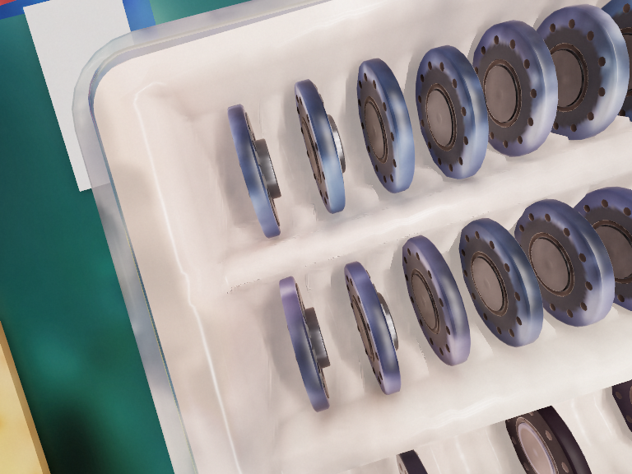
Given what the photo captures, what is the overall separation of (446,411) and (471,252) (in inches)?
2.06

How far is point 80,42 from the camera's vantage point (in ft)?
0.702

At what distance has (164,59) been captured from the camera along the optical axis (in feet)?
0.345

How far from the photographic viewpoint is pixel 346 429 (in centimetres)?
11.5

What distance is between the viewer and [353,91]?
0.460ft

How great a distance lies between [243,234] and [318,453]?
67mm

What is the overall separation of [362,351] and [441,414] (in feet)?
0.122

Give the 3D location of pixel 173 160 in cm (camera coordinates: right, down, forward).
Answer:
(-3.8, -2.0, 10.8)

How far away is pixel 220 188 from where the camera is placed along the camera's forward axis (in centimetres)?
14.4

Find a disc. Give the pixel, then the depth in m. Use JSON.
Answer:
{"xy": [450, 130], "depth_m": 0.126}

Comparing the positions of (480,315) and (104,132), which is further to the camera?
(480,315)

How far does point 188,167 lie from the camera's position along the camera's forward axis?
0.373 feet

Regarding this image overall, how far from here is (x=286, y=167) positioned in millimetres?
146

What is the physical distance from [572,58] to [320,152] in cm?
8.7

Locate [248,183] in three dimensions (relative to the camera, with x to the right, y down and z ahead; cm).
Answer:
(-1.8, -1.4, 10.9)

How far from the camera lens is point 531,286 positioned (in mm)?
111
